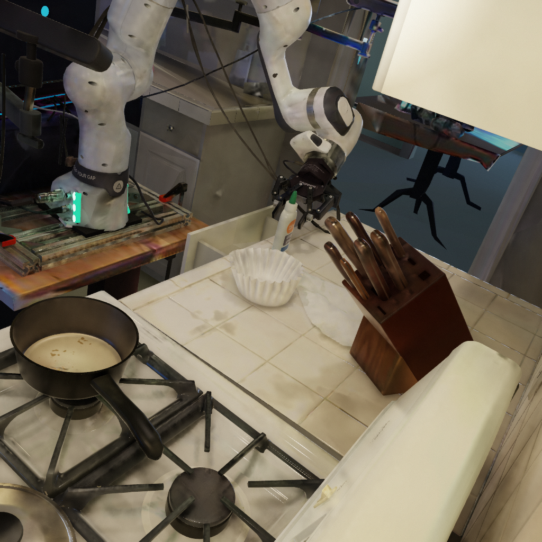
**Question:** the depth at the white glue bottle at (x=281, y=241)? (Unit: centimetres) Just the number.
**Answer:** 119.8

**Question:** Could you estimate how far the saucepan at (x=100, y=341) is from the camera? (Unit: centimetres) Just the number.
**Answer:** 79.5

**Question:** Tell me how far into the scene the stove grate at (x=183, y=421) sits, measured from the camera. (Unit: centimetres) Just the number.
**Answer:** 74.3

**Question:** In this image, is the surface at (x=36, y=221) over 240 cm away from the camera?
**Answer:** No.

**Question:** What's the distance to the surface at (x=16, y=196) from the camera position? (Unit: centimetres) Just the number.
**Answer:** 141.5

